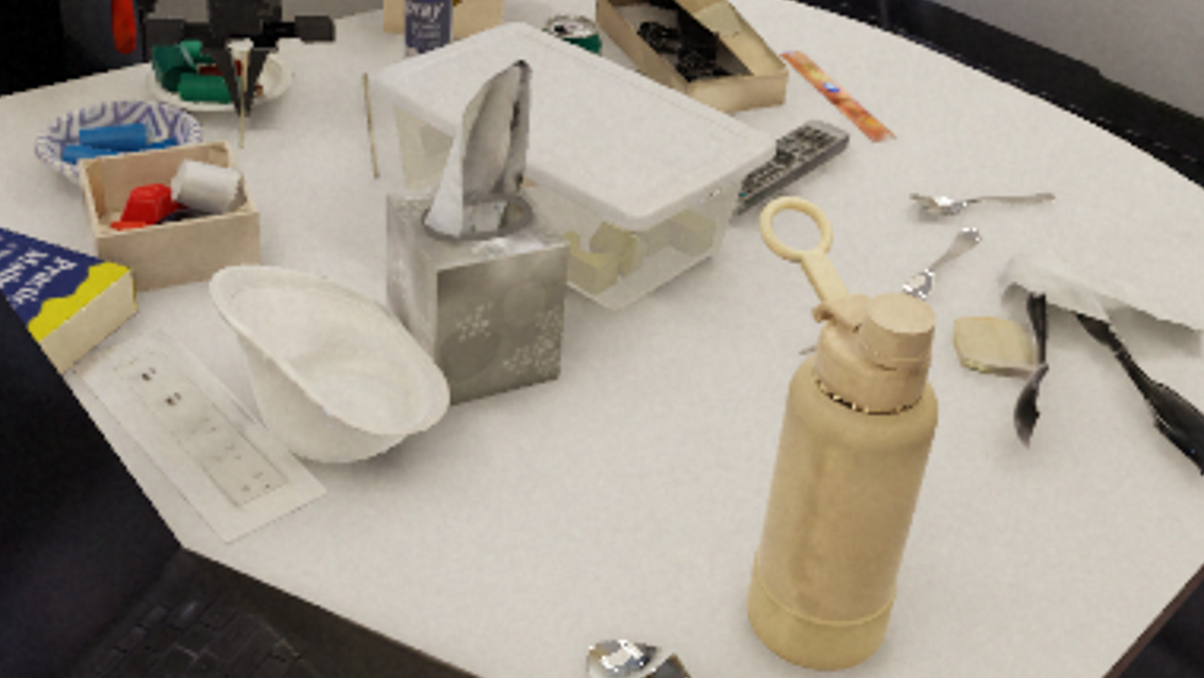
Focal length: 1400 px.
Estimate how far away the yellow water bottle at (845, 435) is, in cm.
81.3
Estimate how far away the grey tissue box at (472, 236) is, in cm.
111.0
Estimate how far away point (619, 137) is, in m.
1.222
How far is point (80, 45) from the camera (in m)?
2.992
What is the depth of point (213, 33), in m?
1.338
